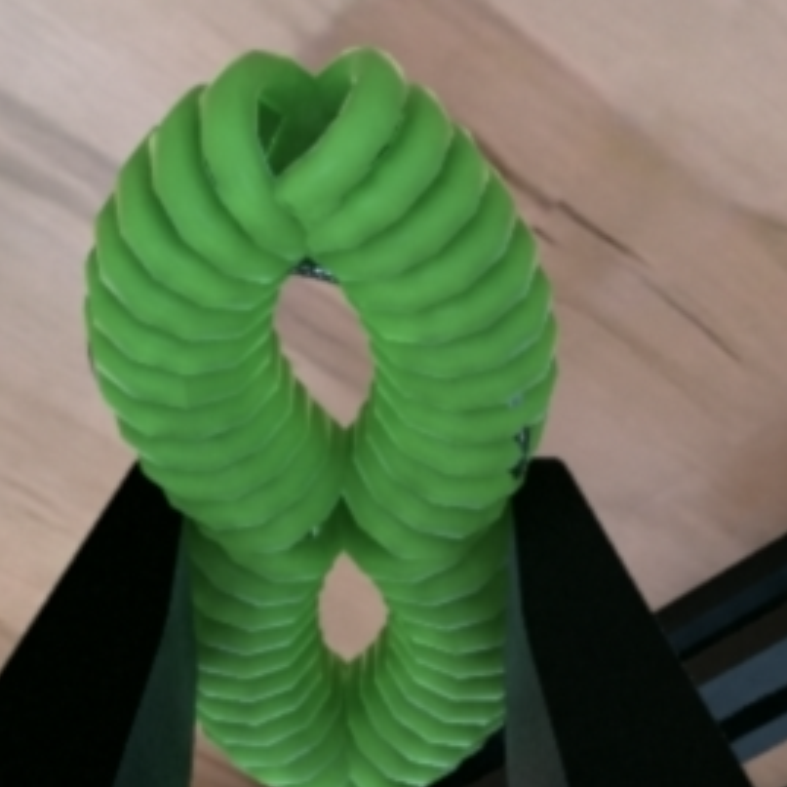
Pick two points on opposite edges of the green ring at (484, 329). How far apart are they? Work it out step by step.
Actual size ~ 2.4 cm
Edges: (152, 477), (554, 357)
Apparent size = sqrt((554 - 152)**2 + (477 - 357)**2) = 420 px
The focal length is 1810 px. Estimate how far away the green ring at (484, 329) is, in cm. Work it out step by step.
Distance from the camera = focal length * actual size / apparent size = 1810 * 2.4 / 420 = 10.3 cm
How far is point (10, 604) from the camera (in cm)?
28.4
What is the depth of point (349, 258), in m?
0.090
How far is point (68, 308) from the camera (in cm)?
24.2
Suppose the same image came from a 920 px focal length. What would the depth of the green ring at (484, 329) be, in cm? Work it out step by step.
Distance from the camera = focal length * actual size / apparent size = 920 * 2.4 / 420 = 5.3 cm
